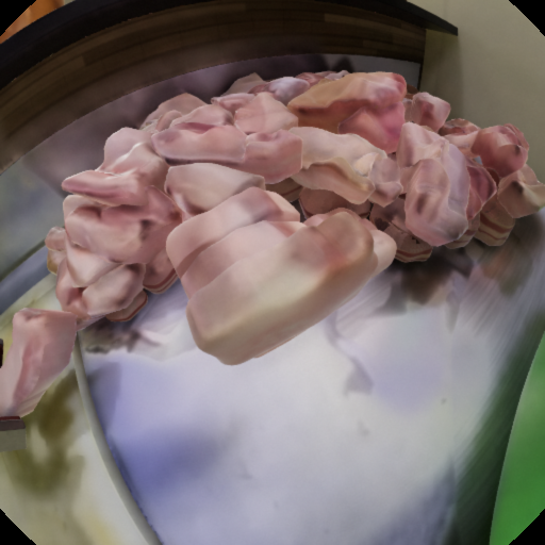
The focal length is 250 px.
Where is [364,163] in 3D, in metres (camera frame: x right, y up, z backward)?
(0.052, 0.062, -0.125)

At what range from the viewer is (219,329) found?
0.213ft

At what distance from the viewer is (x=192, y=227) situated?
0.296 feet

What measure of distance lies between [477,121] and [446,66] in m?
0.12

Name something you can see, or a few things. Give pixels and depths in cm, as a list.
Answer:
- raw meat slice (277, 276): 6.9 cm

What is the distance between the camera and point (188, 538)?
0.06 metres

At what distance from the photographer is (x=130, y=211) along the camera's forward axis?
11.3 centimetres

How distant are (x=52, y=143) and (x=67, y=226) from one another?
0.15 meters

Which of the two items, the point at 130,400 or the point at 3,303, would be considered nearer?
the point at 130,400

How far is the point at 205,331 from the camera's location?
6.5cm

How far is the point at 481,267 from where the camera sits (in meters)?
0.14

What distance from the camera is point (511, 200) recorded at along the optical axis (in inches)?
4.02

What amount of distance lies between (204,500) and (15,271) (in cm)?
32.6

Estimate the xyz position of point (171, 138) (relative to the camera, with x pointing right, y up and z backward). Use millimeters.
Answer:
(-53, 70, -110)

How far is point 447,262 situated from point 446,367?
0.258ft

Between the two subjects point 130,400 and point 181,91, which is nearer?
point 130,400

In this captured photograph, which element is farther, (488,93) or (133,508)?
(488,93)

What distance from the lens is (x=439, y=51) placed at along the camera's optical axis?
250 millimetres
